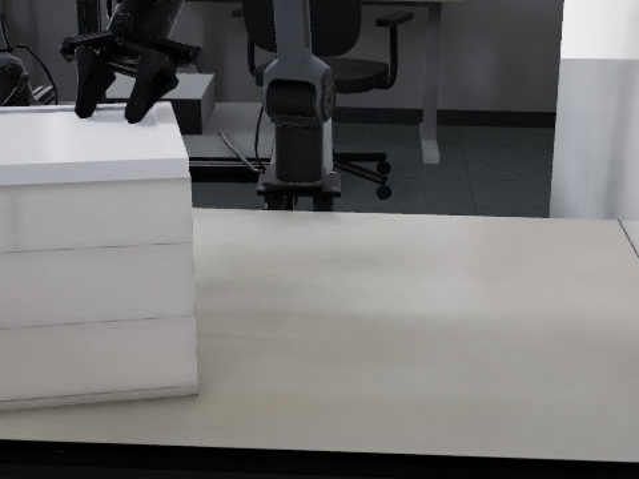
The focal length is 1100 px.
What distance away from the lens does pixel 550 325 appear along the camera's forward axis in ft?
4.019

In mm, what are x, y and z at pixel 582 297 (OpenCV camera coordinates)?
(313, 69, 1305)

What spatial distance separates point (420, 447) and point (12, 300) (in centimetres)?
38.7

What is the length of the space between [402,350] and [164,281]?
0.281m

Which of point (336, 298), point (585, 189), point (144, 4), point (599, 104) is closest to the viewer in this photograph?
point (144, 4)

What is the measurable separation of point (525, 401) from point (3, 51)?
31.47 inches

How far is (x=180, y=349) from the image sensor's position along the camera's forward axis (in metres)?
1.044

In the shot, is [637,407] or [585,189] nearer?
[637,407]

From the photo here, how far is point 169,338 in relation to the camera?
3.407ft

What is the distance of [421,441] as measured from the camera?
3.206ft

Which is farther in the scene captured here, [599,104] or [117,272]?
[599,104]

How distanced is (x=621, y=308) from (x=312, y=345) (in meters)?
0.375

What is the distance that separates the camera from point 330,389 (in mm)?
1073

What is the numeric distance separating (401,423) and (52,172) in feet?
1.259

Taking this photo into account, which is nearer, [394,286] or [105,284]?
[105,284]

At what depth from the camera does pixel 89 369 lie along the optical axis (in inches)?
40.67

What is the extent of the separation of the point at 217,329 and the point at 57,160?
31.5cm

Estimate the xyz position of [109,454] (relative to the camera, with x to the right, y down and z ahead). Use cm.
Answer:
(-18.4, 18.9, 97.6)

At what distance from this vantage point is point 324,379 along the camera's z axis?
3.585ft

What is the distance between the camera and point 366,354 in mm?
1149

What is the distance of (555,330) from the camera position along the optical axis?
1211 millimetres

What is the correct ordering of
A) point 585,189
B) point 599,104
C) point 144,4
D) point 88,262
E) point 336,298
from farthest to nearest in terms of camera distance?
point 585,189
point 599,104
point 336,298
point 144,4
point 88,262

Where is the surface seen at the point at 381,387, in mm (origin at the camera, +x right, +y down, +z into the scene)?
(60, 145, 1076)
